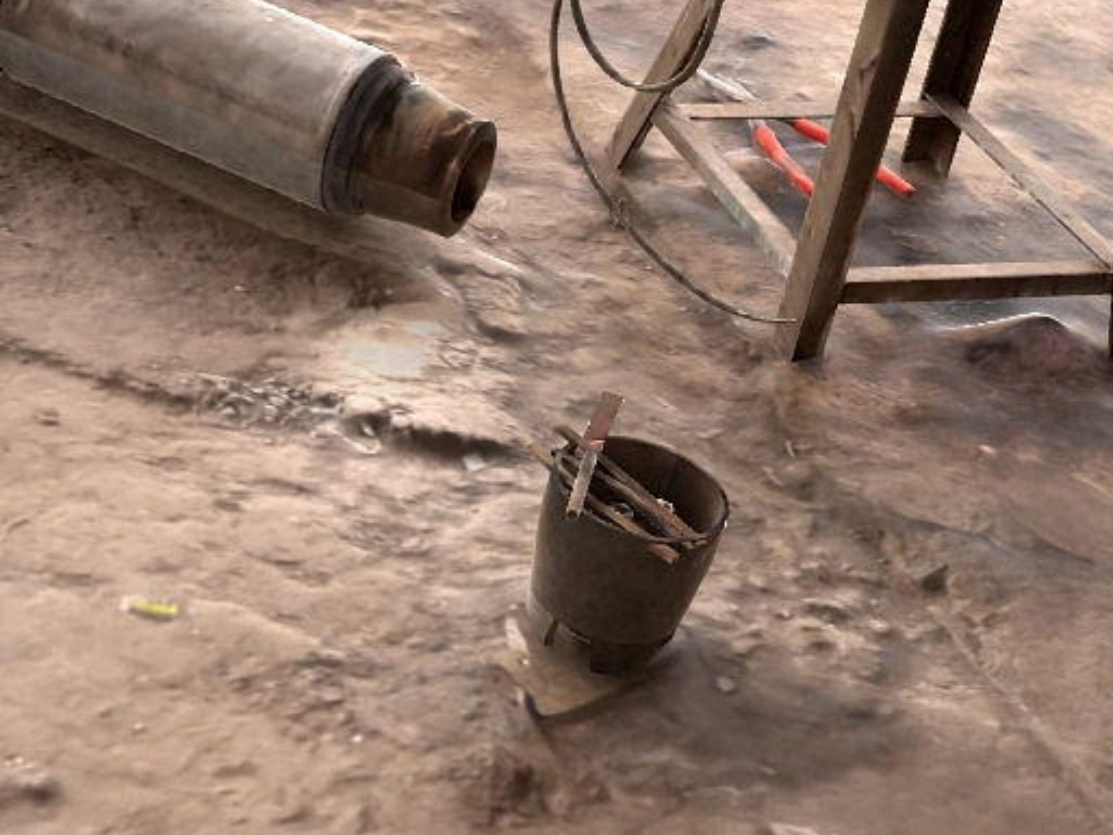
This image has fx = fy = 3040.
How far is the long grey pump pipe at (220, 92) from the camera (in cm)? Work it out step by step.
Actual size ≈ 13.7 cm
Edges: (194, 156), (260, 0)
Size in the image = √((260 − 194)² + (156 − 0)²) = 169 px
Depth = focal length × actual size ÷ size in the image = 3040 × 13.7 ÷ 169 = 246.4 cm
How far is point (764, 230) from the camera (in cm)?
254.4
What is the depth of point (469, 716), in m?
2.044
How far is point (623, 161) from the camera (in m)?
2.720
